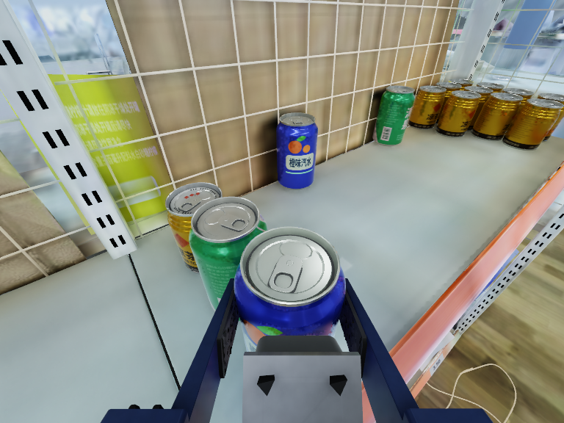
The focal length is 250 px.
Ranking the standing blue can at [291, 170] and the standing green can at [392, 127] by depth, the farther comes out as the standing green can.
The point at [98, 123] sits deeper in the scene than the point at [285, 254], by 14.6 cm.
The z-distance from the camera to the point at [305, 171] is 40.6 cm.
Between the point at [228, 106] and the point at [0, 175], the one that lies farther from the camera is the point at [228, 106].
